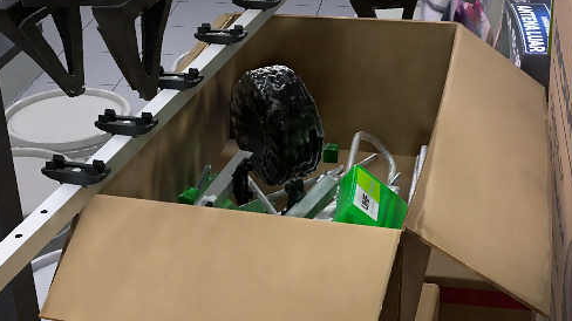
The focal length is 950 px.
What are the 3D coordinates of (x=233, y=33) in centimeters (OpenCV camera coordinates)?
(-4.3, -10.5, 79.0)

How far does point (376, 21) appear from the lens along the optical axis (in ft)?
2.862

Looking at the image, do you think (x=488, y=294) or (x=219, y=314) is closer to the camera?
(x=219, y=314)

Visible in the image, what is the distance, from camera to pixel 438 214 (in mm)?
604

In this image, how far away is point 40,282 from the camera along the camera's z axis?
1.611m

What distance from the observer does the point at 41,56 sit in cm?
58.3

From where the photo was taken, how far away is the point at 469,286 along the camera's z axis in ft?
2.490

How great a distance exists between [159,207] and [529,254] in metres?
0.241

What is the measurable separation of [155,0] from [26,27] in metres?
0.081

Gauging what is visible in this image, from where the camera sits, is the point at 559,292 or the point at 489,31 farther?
the point at 489,31

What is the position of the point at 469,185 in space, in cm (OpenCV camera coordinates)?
(12.5, 1.7, 64.9)

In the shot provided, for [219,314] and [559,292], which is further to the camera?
[559,292]

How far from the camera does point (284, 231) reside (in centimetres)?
58.3

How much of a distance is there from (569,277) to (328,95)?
1.170 feet

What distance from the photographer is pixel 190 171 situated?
2.765 ft

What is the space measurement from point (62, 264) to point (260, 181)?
333mm

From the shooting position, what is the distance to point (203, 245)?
58.3 centimetres
